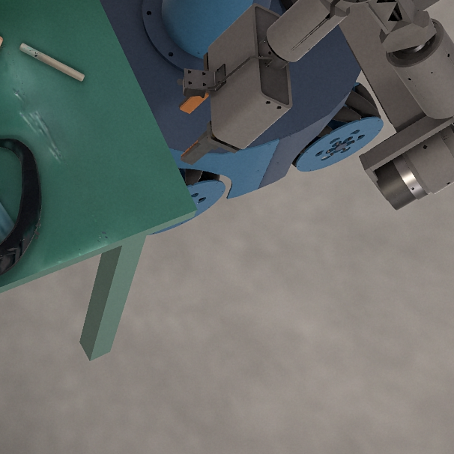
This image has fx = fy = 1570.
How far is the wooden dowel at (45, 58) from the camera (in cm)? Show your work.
True size ~ 9.9 cm
Opposite edges: (20, 45), (83, 78)
Apparent size = sqrt((83 - 20)**2 + (78 - 45)**2) = 71 px
Distance = focal length * true size / apparent size = 1570 * 9.9 / 71 = 218.9 cm
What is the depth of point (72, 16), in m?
2.243
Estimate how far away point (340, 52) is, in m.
2.818
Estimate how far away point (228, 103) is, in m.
1.691
